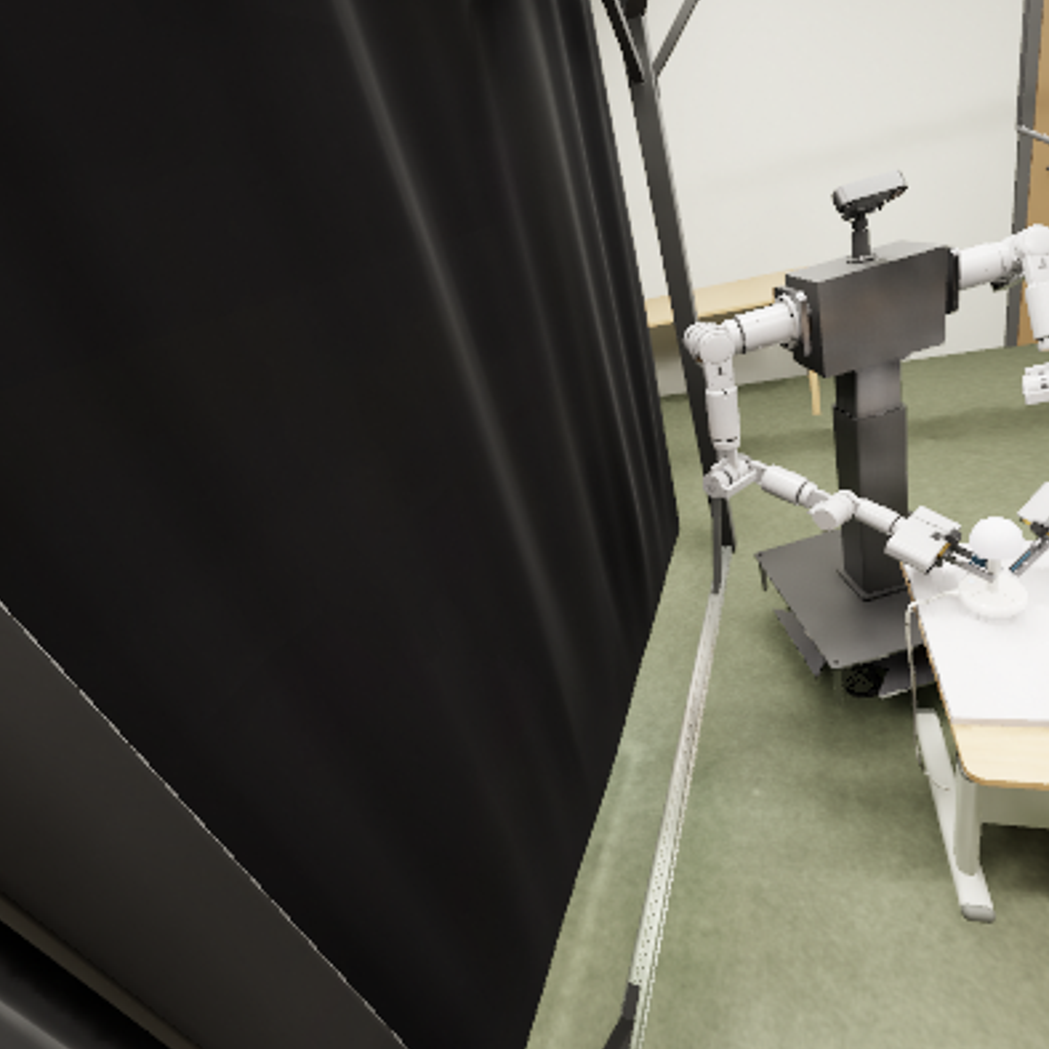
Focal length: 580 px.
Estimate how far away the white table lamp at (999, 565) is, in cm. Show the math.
Real size ≈ 19.6 cm
Edges: (983, 614), (1013, 524)
Apparent size = √((1013 - 983)² + (614 - 524)²) = 95 px
Distance = focal length · real size / apparent size = 580 · 19.6 / 95 = 119.7 cm
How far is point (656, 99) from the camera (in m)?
1.78
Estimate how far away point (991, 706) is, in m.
1.02
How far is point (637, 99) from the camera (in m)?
1.79
